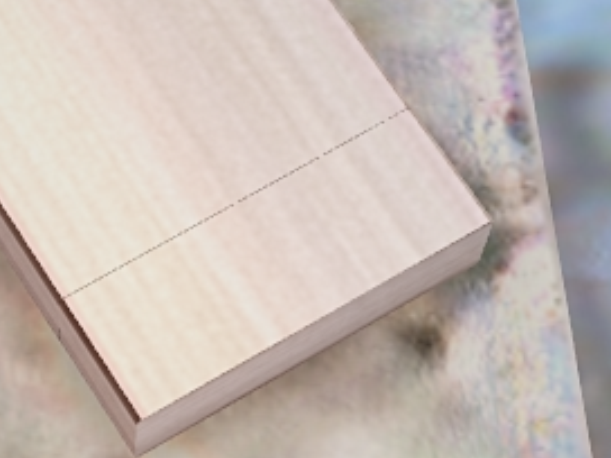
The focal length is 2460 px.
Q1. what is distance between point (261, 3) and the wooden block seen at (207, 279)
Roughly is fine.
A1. Roughly 5 cm in a straight line.

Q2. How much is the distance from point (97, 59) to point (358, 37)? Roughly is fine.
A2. roughly 5 cm

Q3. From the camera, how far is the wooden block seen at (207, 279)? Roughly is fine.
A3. About 42 cm.

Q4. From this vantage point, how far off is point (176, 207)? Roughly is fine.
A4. Estimated at 43 cm.

